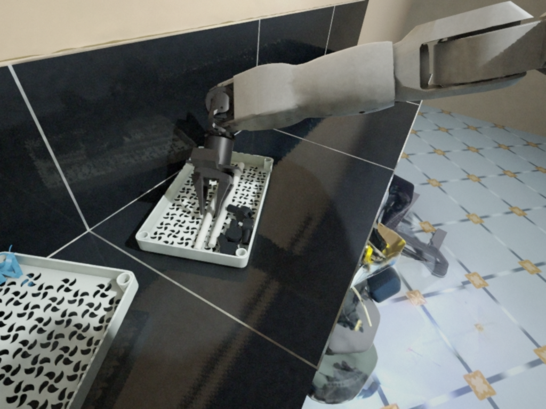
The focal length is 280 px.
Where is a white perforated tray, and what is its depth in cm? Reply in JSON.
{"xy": [86, 277], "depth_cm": 41.7}
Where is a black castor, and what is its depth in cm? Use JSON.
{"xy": [233, 229], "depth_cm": 53.7}
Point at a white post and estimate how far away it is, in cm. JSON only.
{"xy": [205, 224], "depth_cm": 54.9}
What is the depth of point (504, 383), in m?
1.199
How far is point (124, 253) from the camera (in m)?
0.509
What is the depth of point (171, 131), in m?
0.634
